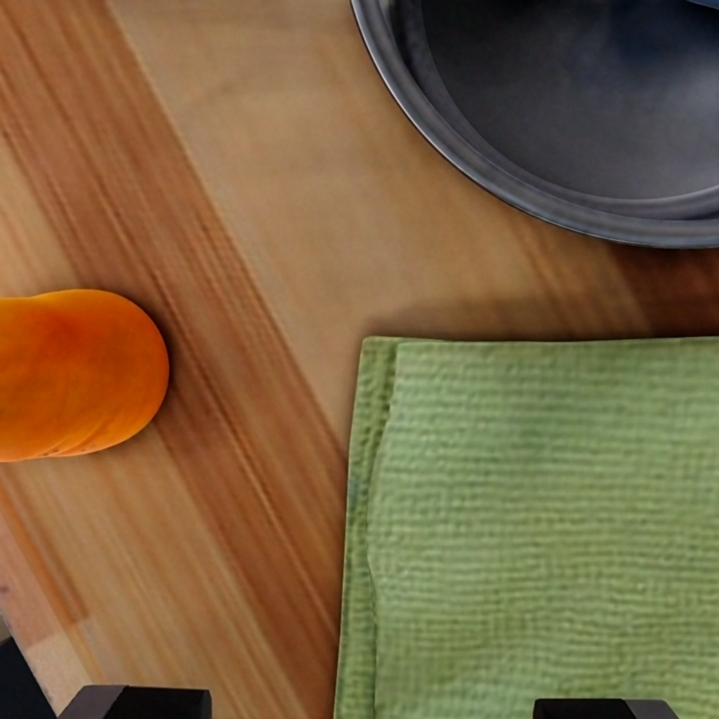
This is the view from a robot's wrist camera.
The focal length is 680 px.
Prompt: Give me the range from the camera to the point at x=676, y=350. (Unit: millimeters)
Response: It's about 113mm away.

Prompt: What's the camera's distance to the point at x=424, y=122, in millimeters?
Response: 96mm or so.

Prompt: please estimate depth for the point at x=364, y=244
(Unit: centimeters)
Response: The camera is 12.6cm from the point at x=364, y=244.

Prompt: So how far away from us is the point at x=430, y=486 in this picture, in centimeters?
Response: Estimated at 11.8cm.

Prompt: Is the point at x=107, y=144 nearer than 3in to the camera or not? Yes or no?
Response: no

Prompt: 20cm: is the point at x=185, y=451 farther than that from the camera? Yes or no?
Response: no

